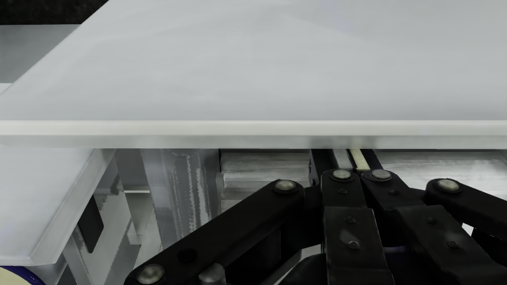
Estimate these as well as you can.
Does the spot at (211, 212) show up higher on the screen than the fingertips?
No.
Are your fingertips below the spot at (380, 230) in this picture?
No.
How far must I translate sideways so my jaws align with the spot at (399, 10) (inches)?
Right: 1.7 inches.
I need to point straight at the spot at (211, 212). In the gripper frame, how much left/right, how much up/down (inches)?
Left: 2.8 inches, down: 4.5 inches.
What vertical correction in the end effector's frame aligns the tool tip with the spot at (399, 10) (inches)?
Up: 1.9 inches.
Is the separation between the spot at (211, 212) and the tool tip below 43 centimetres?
Yes.
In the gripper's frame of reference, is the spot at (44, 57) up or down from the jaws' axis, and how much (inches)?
Up: 1.4 inches.
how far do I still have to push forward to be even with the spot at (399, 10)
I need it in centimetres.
Around 7.3 centimetres.
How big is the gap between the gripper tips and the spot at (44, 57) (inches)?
Around 5.1 inches.
